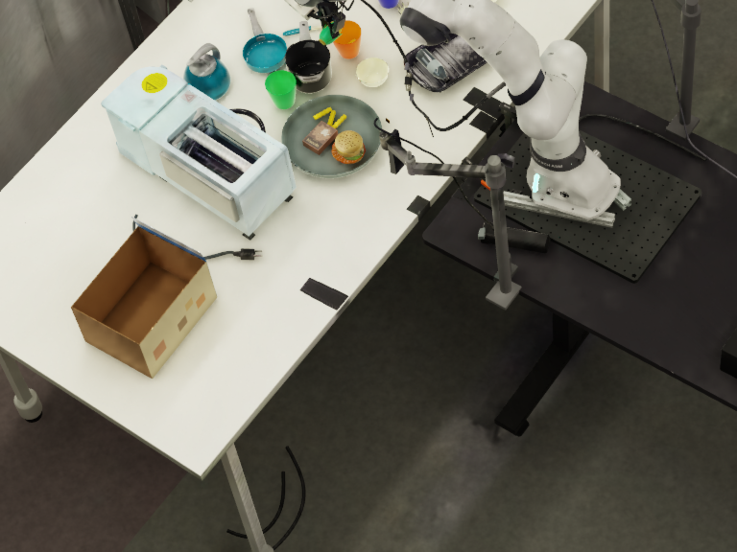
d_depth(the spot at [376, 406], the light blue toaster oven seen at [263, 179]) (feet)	2.4
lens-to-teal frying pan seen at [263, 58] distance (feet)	17.2
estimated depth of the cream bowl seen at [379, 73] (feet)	17.0
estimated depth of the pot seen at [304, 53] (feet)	17.1
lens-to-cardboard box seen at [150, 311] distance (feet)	16.0
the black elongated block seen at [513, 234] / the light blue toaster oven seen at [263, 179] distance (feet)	2.0
